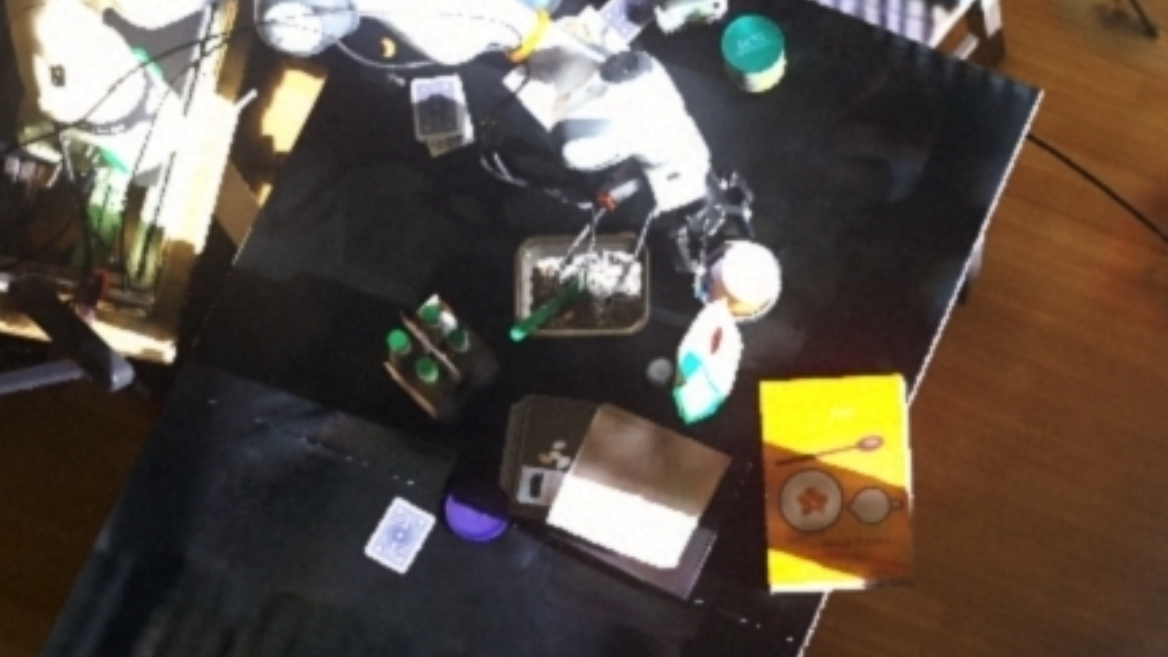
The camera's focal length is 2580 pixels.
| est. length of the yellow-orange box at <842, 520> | 0.29 meters. |
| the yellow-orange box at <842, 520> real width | 0.20 meters. |
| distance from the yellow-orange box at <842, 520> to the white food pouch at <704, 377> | 0.27 meters. |
